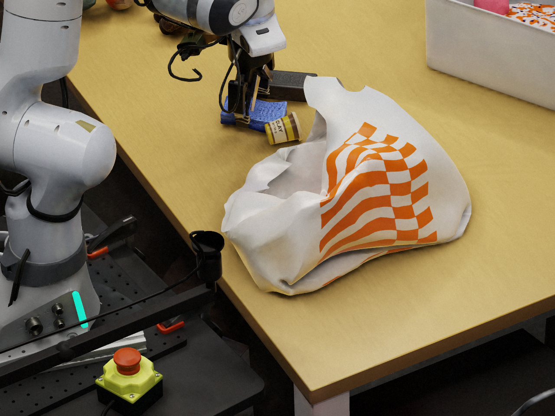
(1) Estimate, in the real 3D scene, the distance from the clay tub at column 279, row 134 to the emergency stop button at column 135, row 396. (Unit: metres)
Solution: 0.60 m
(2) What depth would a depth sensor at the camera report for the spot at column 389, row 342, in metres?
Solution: 2.83 m
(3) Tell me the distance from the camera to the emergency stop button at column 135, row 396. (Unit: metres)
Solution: 2.82 m
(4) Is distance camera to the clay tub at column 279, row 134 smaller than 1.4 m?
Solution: No
